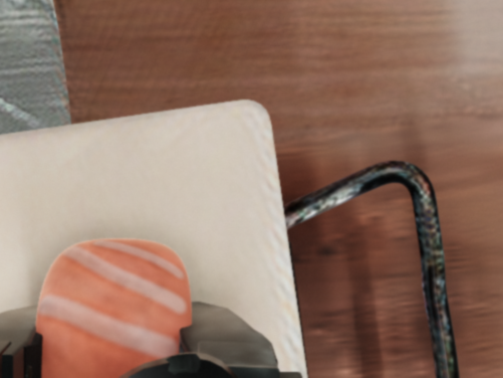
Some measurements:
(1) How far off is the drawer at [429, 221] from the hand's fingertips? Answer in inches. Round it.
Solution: approximately 5 inches
